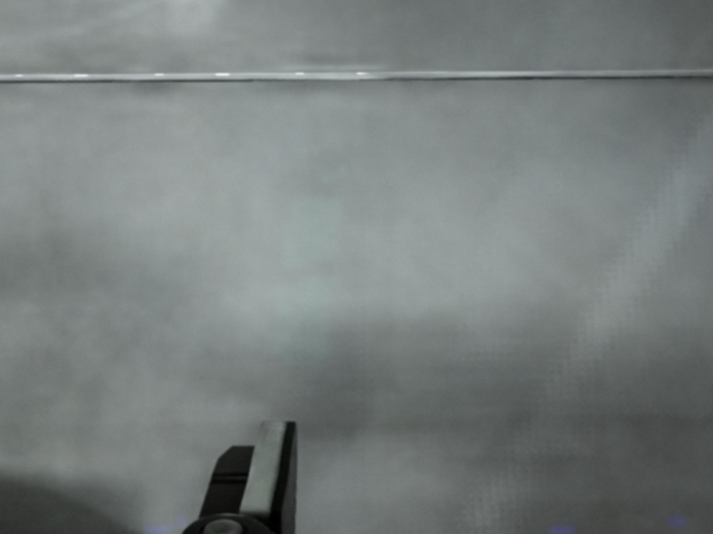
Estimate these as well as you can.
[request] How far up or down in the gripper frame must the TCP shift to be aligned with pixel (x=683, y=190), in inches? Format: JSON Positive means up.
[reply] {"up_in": 1.6}
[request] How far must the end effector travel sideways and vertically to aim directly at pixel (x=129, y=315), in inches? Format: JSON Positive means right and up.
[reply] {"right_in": -3.5, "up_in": 0.4}
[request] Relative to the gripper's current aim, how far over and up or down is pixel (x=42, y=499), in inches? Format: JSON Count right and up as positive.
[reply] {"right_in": -4.1, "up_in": -1.0}
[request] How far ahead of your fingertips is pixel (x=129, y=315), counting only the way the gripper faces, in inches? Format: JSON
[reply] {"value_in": 2.1}
